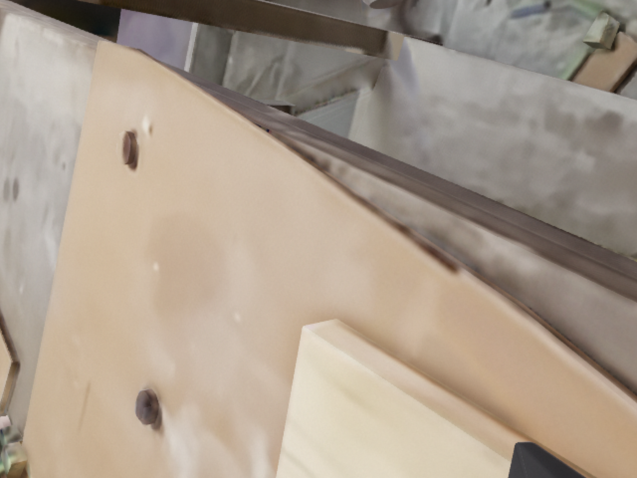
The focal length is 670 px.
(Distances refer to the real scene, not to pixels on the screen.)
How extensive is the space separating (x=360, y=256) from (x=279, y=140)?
64 mm

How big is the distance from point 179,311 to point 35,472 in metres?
0.271

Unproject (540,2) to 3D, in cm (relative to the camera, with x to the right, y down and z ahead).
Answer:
(30.9, -33.3, 96.8)

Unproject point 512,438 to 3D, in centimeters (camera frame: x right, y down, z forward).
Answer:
(5.3, 5.5, 19.5)

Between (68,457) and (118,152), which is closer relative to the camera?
(118,152)

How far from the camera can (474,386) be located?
210 mm

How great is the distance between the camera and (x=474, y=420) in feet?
0.655

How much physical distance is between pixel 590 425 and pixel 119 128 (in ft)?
0.905

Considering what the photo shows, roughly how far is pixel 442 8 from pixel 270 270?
3.016 feet

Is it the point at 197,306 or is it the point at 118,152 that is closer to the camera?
the point at 197,306

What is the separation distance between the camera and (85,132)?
39.6 centimetres

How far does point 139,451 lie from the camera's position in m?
0.374

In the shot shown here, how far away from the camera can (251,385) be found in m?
0.292

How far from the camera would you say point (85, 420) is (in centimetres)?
42.8

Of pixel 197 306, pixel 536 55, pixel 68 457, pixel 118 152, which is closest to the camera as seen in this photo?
pixel 197 306

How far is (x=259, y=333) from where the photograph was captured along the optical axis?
0.285 metres

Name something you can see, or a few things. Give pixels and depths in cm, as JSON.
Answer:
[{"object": "small brown scrap", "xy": [600, 65], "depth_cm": 90.4}]

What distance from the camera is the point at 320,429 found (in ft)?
0.770
